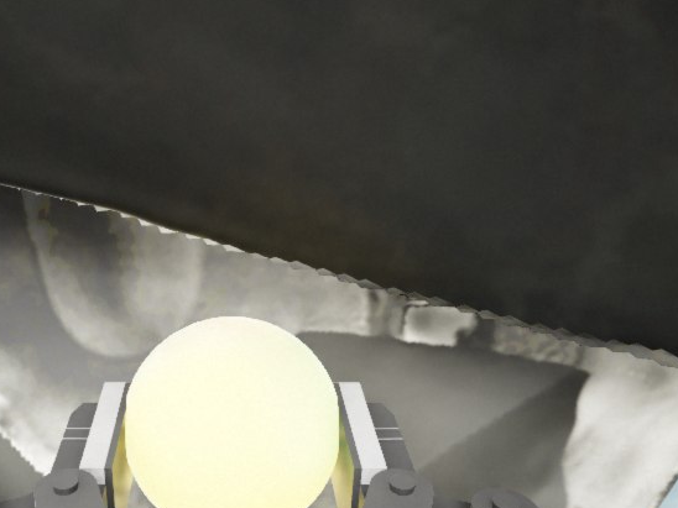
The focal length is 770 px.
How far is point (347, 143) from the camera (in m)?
0.17
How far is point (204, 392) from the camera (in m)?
0.16
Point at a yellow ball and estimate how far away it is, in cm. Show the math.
Location: (192, 444)
Edges: (124, 427), (339, 427)
Apparent span = 339 - 124 = 215 px
Actual span ≈ 4.7 cm
Distance from the camera = focal length × actual span / apparent span = 770 × 4.7 / 215 = 16.8 cm
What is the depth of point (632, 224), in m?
0.17
